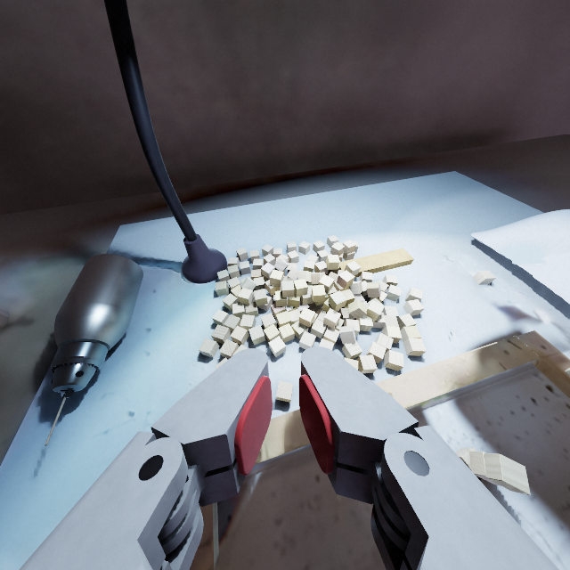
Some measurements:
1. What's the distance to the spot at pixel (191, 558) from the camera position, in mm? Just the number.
61
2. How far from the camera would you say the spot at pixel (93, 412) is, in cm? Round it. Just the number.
13
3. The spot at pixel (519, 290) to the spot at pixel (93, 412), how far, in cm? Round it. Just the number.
37
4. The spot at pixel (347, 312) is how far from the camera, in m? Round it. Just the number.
0.16
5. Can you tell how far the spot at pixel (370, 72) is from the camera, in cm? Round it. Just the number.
44
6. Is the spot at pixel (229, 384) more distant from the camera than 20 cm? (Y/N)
N.
